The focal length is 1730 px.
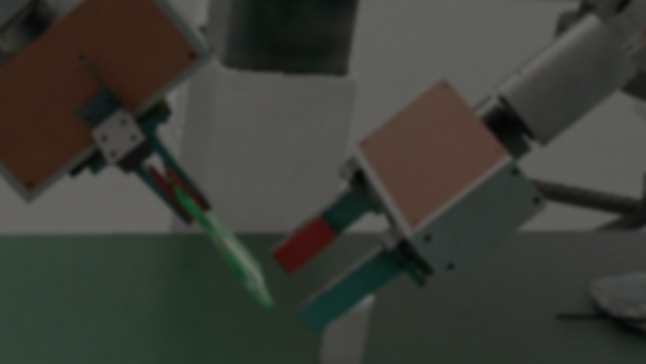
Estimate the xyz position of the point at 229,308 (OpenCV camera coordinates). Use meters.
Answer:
(-0.081, 0.110, 1.500)

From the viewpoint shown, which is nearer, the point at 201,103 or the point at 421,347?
the point at 421,347

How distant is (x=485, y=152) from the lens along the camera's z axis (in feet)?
3.613

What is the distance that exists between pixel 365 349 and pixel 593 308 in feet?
0.856

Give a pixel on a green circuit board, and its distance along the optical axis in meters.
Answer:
(221, 237), 1.134 meters

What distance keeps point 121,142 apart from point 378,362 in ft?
1.503

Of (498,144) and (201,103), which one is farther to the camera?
(201,103)

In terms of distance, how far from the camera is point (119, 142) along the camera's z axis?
1.064m

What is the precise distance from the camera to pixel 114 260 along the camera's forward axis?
1.556 meters

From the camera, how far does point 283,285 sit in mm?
1560

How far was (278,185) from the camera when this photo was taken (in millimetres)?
1692

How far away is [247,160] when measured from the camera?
1673 mm

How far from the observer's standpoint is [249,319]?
58.59 inches

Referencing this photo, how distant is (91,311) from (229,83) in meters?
0.293

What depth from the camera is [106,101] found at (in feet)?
3.521

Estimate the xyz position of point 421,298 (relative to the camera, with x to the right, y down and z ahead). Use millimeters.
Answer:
(90, 106, 1579)

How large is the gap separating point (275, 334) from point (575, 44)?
1.487 ft

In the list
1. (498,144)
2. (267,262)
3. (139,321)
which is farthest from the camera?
(267,262)
